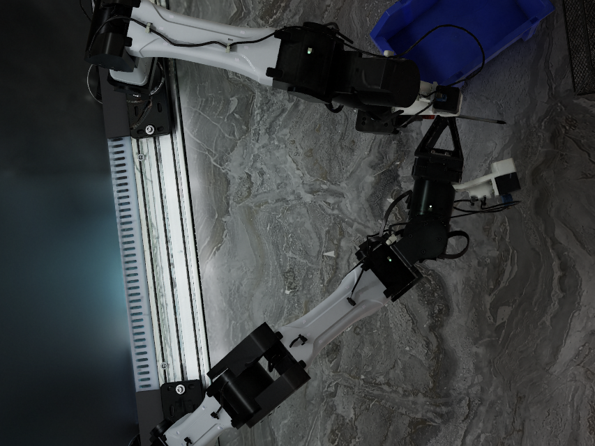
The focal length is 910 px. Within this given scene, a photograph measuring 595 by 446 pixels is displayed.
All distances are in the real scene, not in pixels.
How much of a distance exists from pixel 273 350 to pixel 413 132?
1.662 ft

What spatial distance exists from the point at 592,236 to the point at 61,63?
0.931 meters

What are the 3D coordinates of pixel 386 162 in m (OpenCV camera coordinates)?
(0.145, -0.099, 1.471)

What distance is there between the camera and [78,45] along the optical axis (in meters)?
1.566

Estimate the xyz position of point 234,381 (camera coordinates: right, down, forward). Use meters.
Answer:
(-0.079, 0.201, 1.151)

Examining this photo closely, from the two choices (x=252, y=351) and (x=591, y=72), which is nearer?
(x=591, y=72)

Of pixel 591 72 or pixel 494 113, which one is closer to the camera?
pixel 591 72

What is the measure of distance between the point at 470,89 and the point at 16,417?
0.939 metres

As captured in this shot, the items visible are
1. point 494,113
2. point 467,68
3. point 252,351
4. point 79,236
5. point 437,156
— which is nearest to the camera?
point 252,351

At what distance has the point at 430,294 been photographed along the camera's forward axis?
145.0 cm

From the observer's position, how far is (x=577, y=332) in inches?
55.57

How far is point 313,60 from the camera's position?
1074 mm

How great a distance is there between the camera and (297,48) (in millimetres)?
1072

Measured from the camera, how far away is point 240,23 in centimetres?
152.1

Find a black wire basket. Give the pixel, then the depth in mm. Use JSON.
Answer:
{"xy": [592, 69], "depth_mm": 1052}

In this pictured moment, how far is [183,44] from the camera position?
1.064 m

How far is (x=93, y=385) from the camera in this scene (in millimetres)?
1535

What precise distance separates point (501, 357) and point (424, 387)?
0.132 metres
